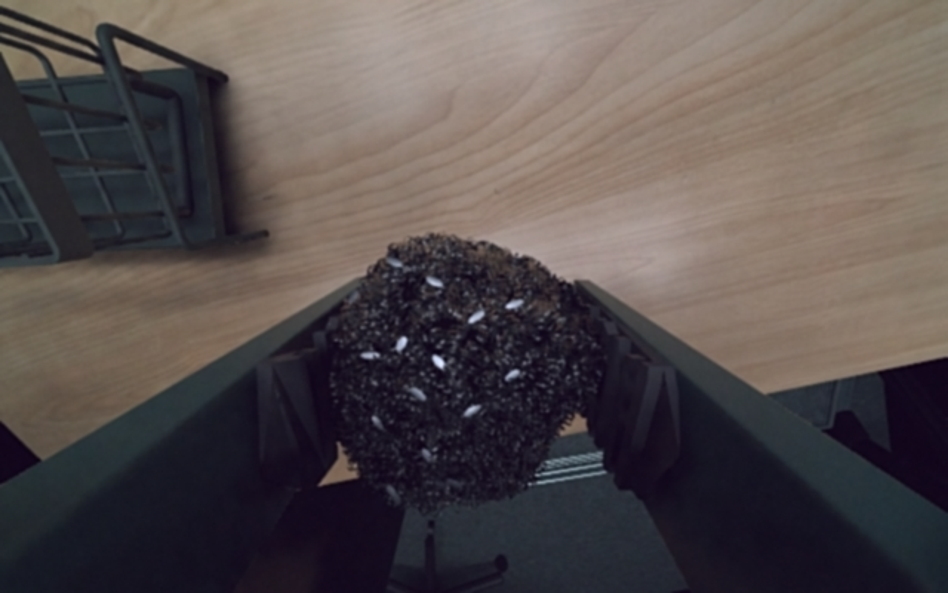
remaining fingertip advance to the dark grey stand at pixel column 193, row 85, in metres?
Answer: Something like 0.108 m.
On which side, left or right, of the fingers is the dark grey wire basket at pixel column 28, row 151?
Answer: My answer: left.
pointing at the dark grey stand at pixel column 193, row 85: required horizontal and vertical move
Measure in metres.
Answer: Shift it 0.153 m to the left and 0.090 m up.
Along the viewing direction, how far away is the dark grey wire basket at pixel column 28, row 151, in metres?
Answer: Its depth is about 0.094 m.
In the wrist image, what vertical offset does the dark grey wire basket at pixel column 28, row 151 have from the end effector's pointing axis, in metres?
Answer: 0.047 m up relative to the gripper axis.
